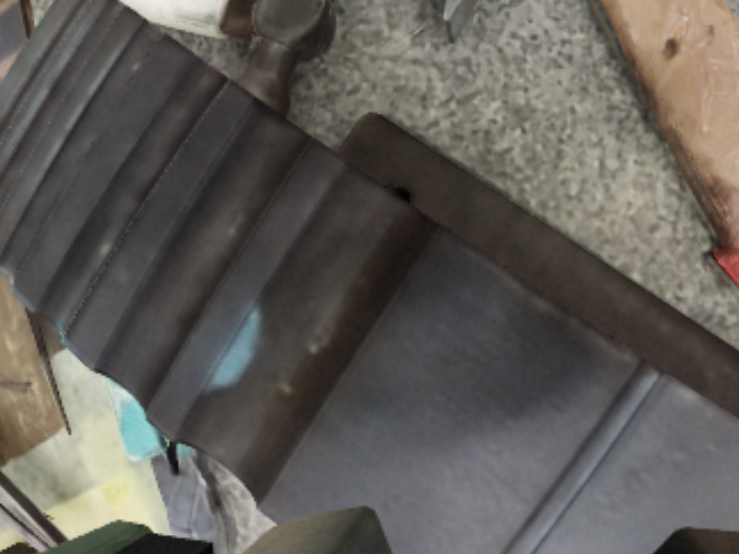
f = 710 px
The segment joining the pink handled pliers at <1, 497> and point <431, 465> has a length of 22.1 centimetres.
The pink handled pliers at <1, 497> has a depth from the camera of 25.0 centimetres.
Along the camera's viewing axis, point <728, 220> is 18.8 centimetres out.
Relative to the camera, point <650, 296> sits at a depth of 20.0 centimetres.
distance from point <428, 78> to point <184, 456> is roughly 14.6 centimetres
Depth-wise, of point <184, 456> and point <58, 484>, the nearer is point <184, 456>.
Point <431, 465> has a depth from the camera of 10.7 centimetres.
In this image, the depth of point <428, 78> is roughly 22.0 centimetres.
